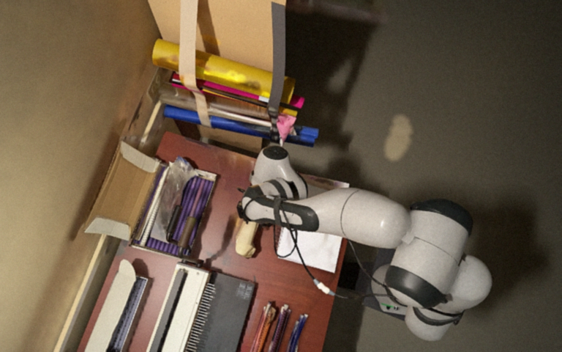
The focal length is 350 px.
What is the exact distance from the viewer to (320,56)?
2.292 m

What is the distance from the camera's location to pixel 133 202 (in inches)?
46.62

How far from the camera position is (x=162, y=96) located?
128.8cm

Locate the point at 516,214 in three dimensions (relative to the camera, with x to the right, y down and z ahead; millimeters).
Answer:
(1429, 233, 2137)

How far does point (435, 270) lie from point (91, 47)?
880 millimetres

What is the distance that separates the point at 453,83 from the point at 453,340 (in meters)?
1.569

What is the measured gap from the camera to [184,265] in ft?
3.619

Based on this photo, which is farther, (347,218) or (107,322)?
(107,322)

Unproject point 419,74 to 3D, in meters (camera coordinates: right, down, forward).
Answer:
(0.914, -0.668, 2.319)

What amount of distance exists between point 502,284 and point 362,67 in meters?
1.551

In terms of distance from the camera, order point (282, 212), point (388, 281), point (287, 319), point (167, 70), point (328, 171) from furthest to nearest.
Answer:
point (328, 171), point (167, 70), point (287, 319), point (282, 212), point (388, 281)

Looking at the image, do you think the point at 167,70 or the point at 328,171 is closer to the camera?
the point at 167,70

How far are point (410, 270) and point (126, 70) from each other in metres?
0.912

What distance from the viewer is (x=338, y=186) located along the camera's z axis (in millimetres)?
1325

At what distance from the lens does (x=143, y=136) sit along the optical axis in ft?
4.146

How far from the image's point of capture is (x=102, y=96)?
3.049 feet

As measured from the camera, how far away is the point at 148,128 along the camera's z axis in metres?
1.273
